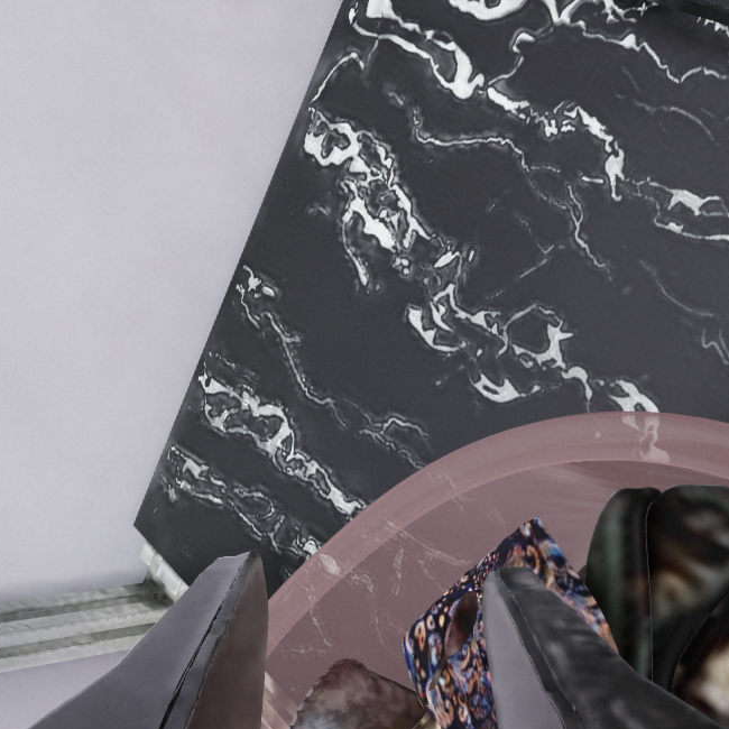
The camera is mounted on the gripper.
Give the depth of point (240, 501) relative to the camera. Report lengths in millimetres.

approximately 705 millimetres

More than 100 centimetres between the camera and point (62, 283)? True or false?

false

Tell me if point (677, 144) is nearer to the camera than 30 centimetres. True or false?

false

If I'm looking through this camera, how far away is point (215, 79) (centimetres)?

approximately 65.5 centimetres

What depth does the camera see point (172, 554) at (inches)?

approximately 29.3 inches

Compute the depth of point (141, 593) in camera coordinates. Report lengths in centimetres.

approximately 79.2 centimetres

